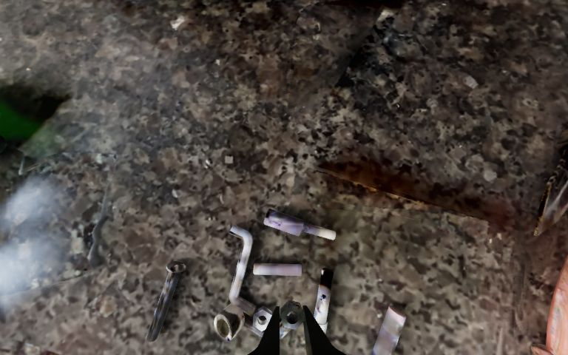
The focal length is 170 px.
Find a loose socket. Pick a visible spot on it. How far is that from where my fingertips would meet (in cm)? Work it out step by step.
Where the fingertips would meet: pixel (292, 311), depth ≈ 8.4 cm
Loose socket: pixel (222, 328), depth ≈ 10.6 cm
Ahead = object depth - fingertip depth = 10.6 - 8.4 = 2.2 cm
Right of the fingertips ≈ -4.2 cm
Down from the fingertips ≈ 2.8 cm
Distance = sqrt(ahead^2 + right^2 + down^2) = sqrt(2.2^2 + (-4.2)^2 + 2.8^2) = 5.5 cm
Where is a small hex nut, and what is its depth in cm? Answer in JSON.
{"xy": [288, 324], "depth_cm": 7.8}
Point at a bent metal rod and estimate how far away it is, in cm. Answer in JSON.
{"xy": [234, 297], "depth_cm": 11.0}
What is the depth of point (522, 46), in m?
0.127
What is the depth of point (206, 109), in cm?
12.4
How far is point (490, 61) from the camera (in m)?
0.126
